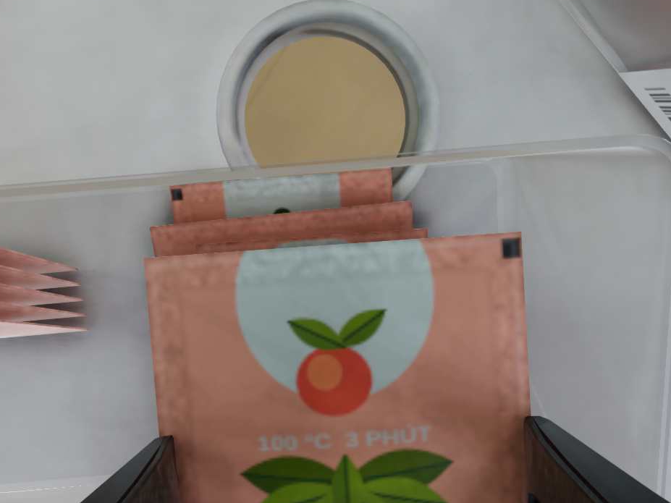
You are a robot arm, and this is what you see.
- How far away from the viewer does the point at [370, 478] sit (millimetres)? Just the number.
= 94
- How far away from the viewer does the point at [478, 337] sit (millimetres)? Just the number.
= 95
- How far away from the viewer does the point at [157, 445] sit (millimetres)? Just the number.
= 93
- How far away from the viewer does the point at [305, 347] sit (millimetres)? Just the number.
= 94
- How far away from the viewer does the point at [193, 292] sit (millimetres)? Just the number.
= 95
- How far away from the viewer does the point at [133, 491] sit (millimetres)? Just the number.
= 77
